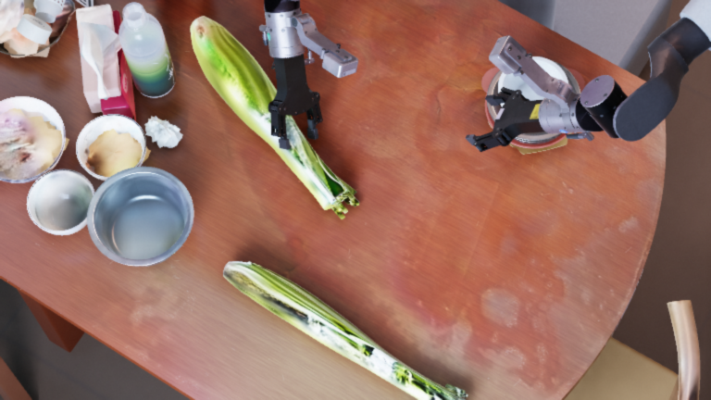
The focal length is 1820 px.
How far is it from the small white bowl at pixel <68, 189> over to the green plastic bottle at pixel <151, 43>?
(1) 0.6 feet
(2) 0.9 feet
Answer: 2
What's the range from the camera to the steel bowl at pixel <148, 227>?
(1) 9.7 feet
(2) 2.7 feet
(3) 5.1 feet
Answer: 1
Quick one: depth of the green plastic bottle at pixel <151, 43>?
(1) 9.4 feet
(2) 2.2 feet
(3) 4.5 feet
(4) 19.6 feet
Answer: 1
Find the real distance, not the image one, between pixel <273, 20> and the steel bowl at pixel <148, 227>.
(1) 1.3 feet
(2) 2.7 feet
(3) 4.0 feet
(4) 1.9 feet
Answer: 1
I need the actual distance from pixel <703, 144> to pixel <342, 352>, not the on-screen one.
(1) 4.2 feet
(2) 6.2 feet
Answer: 1
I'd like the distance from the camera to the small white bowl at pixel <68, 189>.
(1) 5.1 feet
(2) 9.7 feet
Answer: 2
